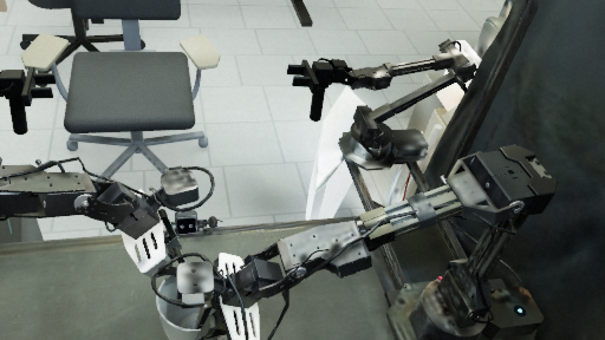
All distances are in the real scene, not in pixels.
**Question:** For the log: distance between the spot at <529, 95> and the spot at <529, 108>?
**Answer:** 26 mm.

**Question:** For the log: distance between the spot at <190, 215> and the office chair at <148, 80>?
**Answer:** 1103 mm.

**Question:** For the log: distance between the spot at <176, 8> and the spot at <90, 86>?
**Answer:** 489 mm.

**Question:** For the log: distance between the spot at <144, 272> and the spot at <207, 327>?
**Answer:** 121 mm.

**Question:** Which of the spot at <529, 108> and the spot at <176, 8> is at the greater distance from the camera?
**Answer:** The spot at <176, 8>.

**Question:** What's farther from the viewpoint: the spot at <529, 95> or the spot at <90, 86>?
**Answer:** The spot at <90, 86>.

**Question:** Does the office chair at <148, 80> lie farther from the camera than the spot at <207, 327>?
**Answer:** Yes.

